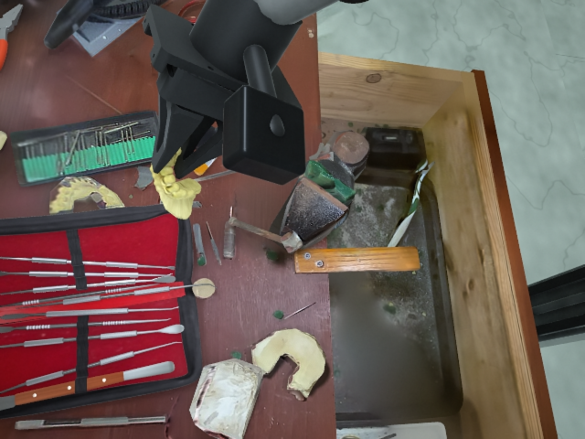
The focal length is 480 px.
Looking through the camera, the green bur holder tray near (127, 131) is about 53.3 centimeters away.
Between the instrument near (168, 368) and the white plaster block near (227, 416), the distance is 7.6 centimeters.
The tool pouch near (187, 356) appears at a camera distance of 45.7 centimeters.
